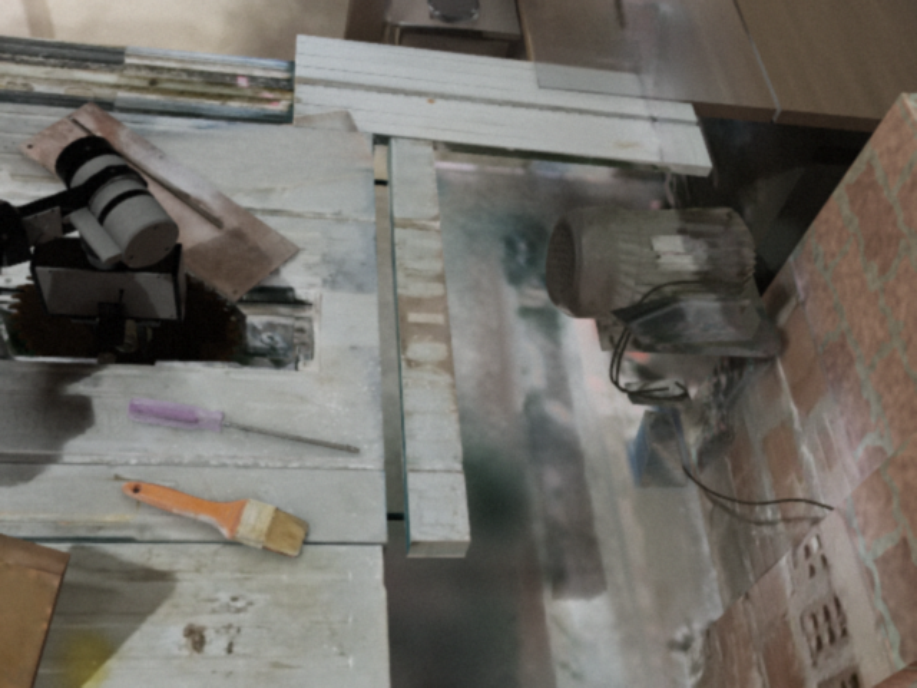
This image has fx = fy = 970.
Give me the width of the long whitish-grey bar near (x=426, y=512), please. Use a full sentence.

The breadth of the long whitish-grey bar near (x=426, y=512) is about 66 mm.

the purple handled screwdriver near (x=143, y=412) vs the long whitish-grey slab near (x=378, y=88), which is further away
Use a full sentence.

When the purple handled screwdriver near (x=143, y=412) and the long whitish-grey slab near (x=378, y=88) are compared by camera distance, the farther is the long whitish-grey slab.

